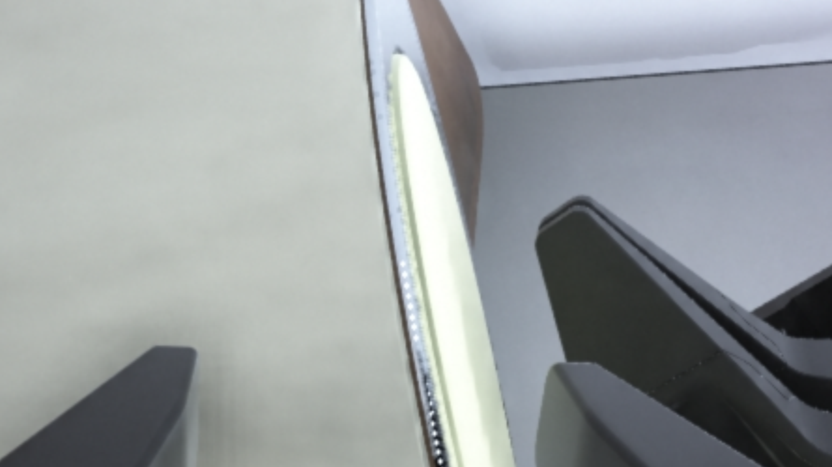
Q1. How far must the end effector travel sideways and vertically to aim directly at the point at (765, 413)? [cm] Tell me briefly.
A1. Roughly 7.3 cm right and 5.0 cm down.

Q2. How far does the TCP still need to travel forward to reach the level of the point at (79, 71)? [cm] Tell me briefly.
A2. 5.3 cm from the fingertips.

Q3. How far do I shift left or right to line up with the point at (79, 71)? [cm] Tell me briefly.
A3. 3.4 cm left.

